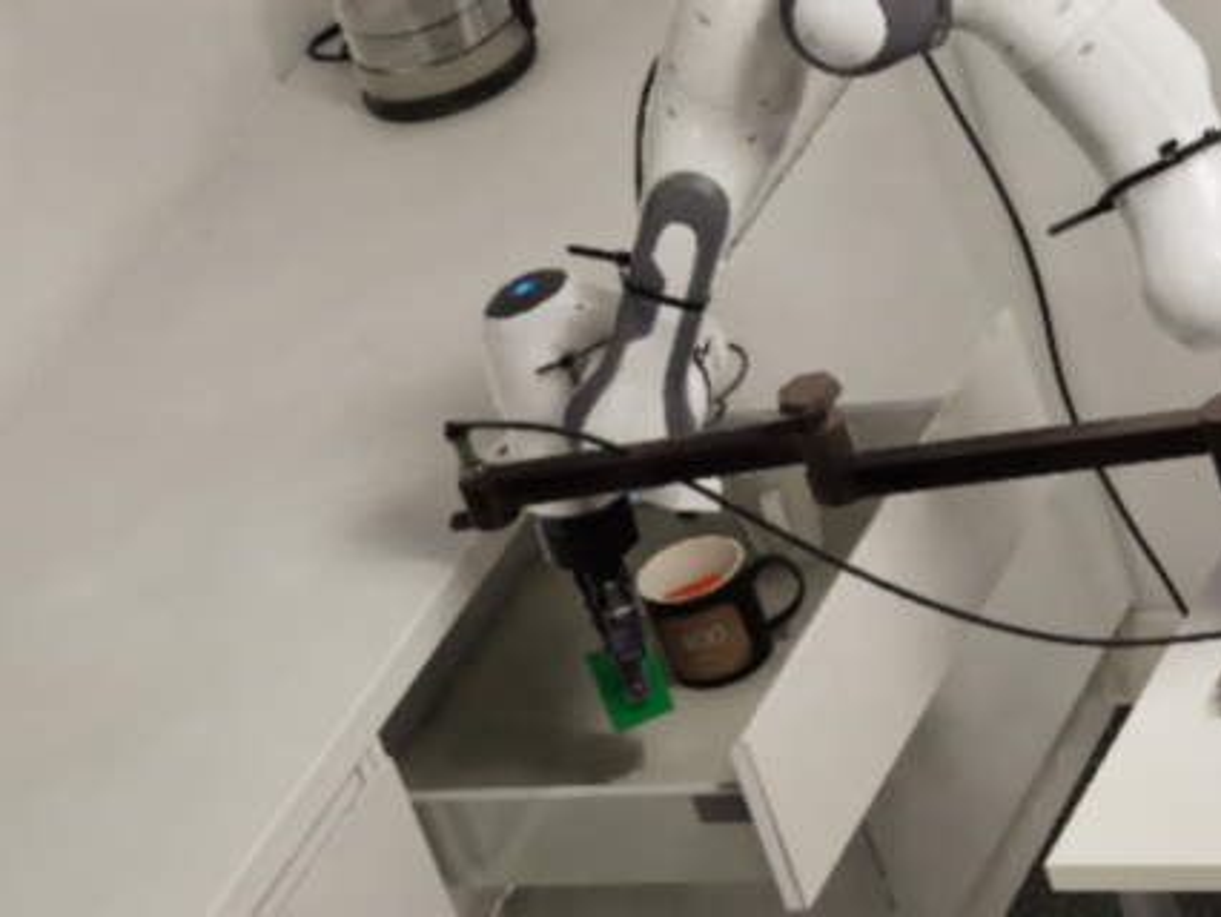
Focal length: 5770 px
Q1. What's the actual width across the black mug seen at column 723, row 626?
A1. around 0.13 meters

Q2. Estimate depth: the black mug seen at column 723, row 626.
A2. around 4.58 meters

